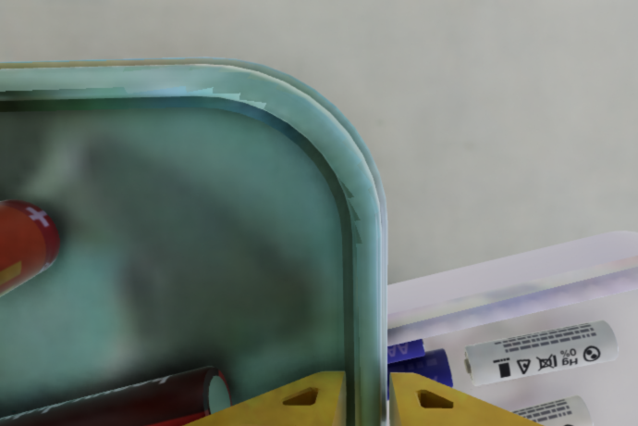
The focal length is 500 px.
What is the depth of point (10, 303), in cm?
9.0
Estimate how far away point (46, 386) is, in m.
0.094
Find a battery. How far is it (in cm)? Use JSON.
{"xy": [517, 361], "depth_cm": 16.4}
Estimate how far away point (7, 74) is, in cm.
7.3
